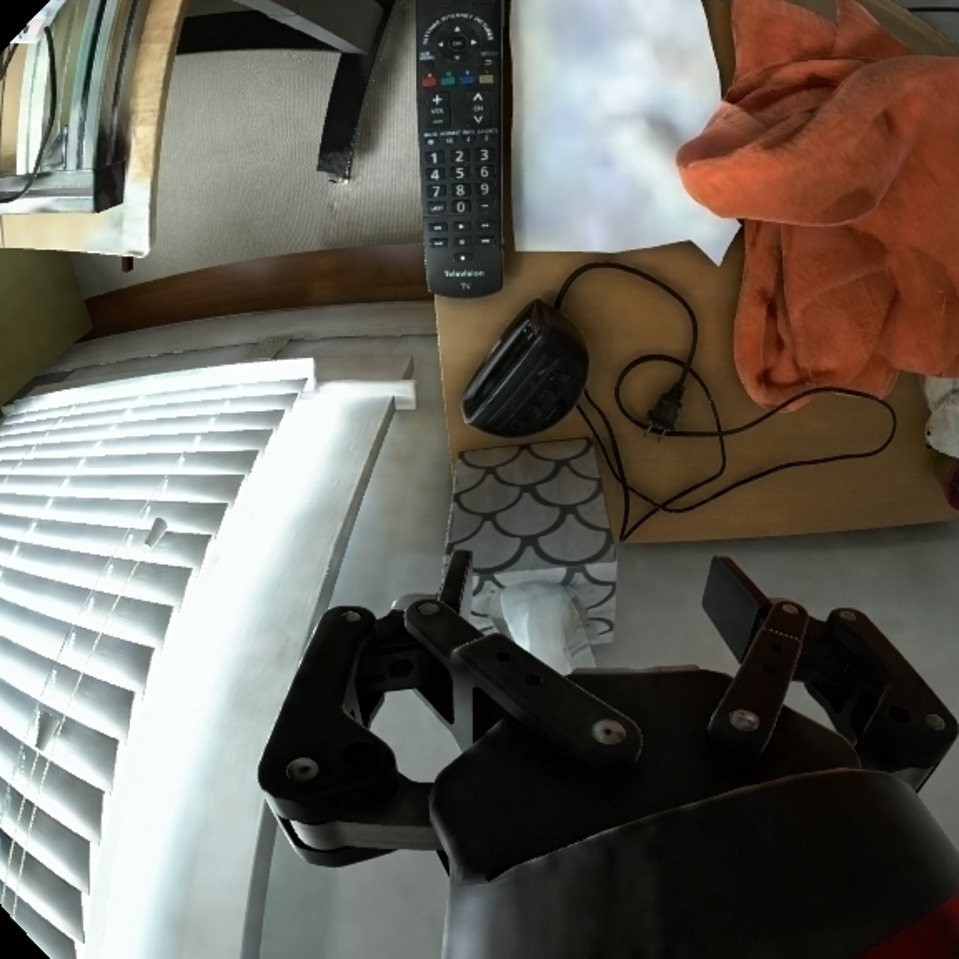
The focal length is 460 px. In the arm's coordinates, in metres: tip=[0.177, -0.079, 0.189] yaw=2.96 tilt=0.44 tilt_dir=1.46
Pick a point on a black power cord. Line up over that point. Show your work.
Black power cord: pixel (663, 418)
Going straight down, the gripper lands at: (555, 368)
Offset right in the picture: about 0.093 m
Offset up in the picture: about -0.050 m
Picture right, in the arm's axes = (cos(yaw), sin(yaw)) = (cos(2.96), sin(2.96)) = (-0.984, 0.181)
Picture up, in the arm's axes = (-sin(yaw), cos(yaw)) = (-0.181, -0.984)
Move = offset right * picture right + offset up * picture up = 0.093 * (-0.984, 0.181) + (-0.050) * (-0.181, -0.984) = (-0.082, 0.066) m
Goal = tip + move = (0.177, -0.079) + (-0.082, 0.066) = (0.095, -0.013) m
Length of the move = sqrt((-0.082)^2 + 0.066^2) = 0.105 m
Already lined up (within 0.02 m)? 0.105 >= 0.02, so no
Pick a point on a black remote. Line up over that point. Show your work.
Black remote: pixel (477, 208)
Going straight down, the gripper lands at: (555, 368)
Offset right in the picture: about -0.052 m
Offset up in the picture: about 0.098 m
Picture right, in the arm's axes = (cos(yaw), sin(yaw)) = (cos(2.96), sin(2.96)) = (-0.984, 0.181)
Picture up, in the arm's axes = (-sin(yaw), cos(yaw)) = (-0.181, -0.984)
Move = offset right * picture right + offset up * picture up = -0.052 * (-0.984, 0.181) + 0.098 * (-0.181, -0.984) = (0.033, -0.106) m
Goal = tip + move = (0.177, -0.079) + (0.033, -0.106) = (0.210, -0.185) m
Length of the move = sqrt(0.033^2 + (-0.106)^2) = 0.111 m
Already lined up (within 0.02 m)? 0.111 >= 0.02, so no
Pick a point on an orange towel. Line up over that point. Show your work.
Orange towel: pixel (948, 258)
Going straight down, the gripper lands at: (555, 368)
Offset right in the picture: about 0.240 m
Offset up in the picture: about 0.137 m
Picture right, in the arm's axes = (cos(yaw), sin(yaw)) = (cos(2.96), sin(2.96)) = (-0.984, 0.181)
Picture up, in the arm's axes = (-sin(yaw), cos(yaw)) = (-0.181, -0.984)
Move = offset right * picture right + offset up * picture up = 0.240 * (-0.984, 0.181) + 0.137 * (-0.181, -0.984) = (-0.261, -0.091) m
Goal = tip + move = (0.177, -0.079) + (-0.261, -0.091) = (-0.084, -0.170) m
Length of the move = sqrt((-0.261)^2 + (-0.091)^2) = 0.276 m
Already lined up (within 0.02 m)? 0.276 >= 0.02, so no
